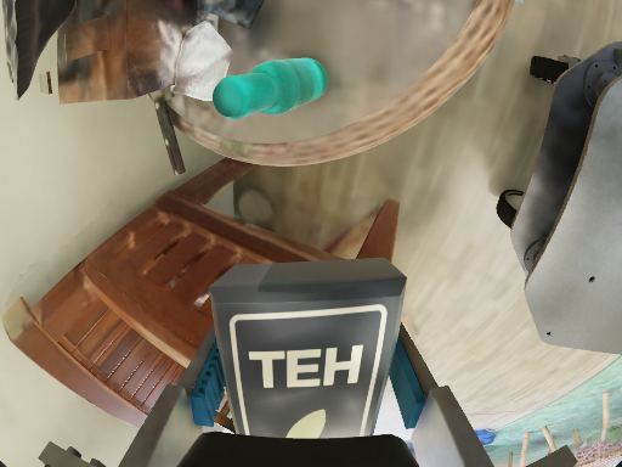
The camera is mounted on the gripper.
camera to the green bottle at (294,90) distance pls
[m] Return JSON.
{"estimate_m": 0.184}
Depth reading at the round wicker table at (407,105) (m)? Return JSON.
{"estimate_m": 0.222}
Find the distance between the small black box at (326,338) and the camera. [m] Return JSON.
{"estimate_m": 0.086}
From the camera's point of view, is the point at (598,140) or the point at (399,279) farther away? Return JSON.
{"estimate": "point at (598,140)"}
